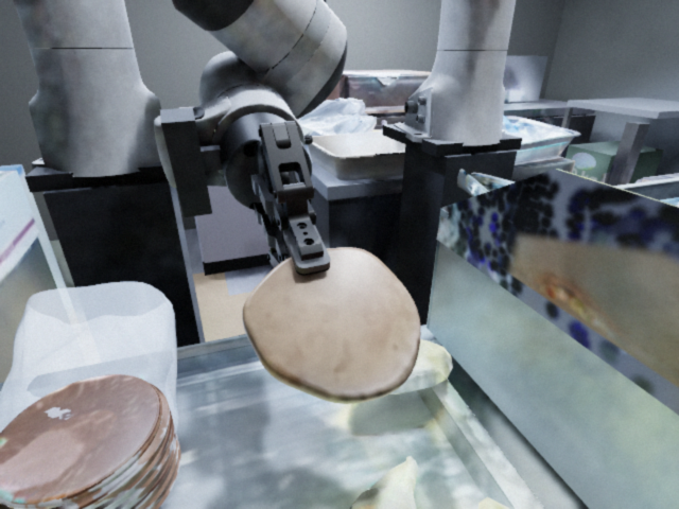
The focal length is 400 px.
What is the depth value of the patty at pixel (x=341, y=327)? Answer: Roughly 0.230 m.
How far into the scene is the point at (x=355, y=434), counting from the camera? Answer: Roughly 0.337 m.
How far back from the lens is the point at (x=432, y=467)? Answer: Roughly 0.310 m.
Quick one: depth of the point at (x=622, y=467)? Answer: Roughly 0.247 m.
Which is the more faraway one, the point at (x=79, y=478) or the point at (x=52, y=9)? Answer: The point at (x=52, y=9).
